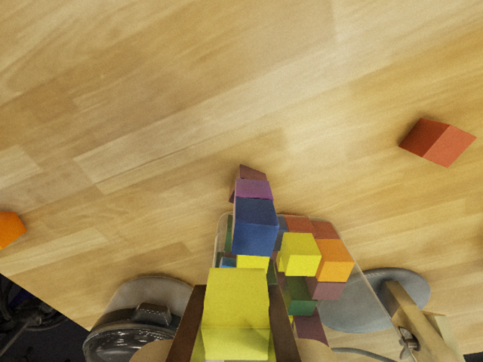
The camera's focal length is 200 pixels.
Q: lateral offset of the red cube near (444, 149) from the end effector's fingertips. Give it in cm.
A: 14.8 cm to the right
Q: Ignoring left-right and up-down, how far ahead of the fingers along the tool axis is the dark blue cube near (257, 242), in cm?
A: around 2.3 cm
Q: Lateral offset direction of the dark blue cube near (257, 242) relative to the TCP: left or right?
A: right
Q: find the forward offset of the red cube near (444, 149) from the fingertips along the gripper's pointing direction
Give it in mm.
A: around 56 mm
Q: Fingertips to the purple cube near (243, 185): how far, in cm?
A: around 7.5 cm
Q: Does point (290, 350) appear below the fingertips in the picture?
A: yes
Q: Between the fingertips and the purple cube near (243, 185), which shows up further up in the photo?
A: the purple cube near (243, 185)
